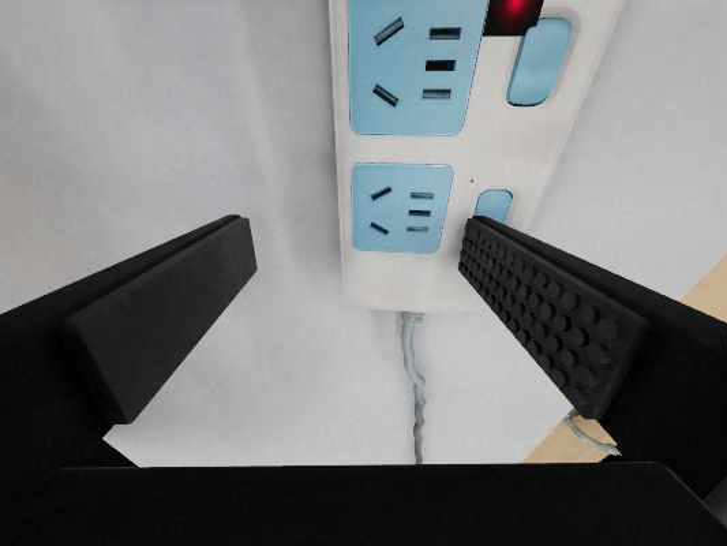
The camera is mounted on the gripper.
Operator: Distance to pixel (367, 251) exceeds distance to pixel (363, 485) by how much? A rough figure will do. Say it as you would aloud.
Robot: Nine centimetres.
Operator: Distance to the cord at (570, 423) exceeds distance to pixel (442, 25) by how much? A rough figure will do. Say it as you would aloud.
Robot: Eighteen centimetres.
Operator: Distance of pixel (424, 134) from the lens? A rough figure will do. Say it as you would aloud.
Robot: Eight centimetres.
